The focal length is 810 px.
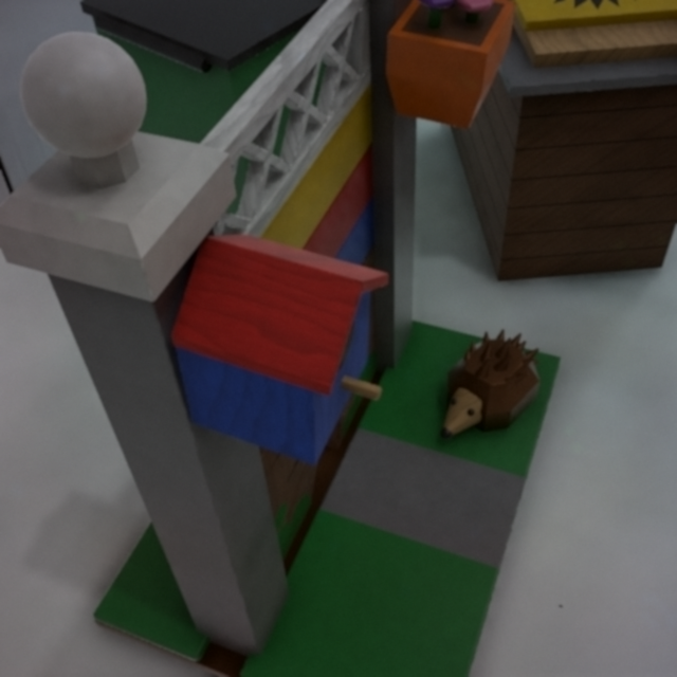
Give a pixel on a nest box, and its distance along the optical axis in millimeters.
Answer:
(268, 348), 164 millimeters

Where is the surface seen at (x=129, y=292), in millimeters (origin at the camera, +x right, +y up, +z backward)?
(-40, 9, -155)

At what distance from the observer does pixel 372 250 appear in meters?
0.335

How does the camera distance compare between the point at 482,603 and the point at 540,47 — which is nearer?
the point at 482,603

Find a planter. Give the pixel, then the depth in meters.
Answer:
(439,41), 0.249 meters

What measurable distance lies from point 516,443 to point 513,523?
0.036 meters

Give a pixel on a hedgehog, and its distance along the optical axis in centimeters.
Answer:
(477, 389), 34.7 centimeters

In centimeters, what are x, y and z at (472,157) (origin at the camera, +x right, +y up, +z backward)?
(7.9, 10.7, -47.7)

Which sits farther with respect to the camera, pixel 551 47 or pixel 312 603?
pixel 551 47

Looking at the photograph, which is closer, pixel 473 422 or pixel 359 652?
pixel 359 652

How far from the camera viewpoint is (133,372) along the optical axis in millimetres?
185

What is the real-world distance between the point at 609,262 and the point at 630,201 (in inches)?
1.60

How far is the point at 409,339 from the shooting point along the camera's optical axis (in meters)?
0.397

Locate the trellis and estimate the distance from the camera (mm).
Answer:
[260, 196], 223 mm

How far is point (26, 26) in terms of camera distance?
461 mm

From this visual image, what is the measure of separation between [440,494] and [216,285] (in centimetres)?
19.6

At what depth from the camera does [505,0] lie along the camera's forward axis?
0.267 m

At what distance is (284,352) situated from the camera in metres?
0.163

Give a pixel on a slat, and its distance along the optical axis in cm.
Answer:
(317, 200), 26.1 cm

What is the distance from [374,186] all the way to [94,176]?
171mm

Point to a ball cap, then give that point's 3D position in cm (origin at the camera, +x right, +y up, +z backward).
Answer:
[76, 216], at (-4.9, 2.3, -15.0)

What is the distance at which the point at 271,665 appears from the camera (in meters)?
0.291

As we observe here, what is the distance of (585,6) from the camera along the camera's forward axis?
0.364 m
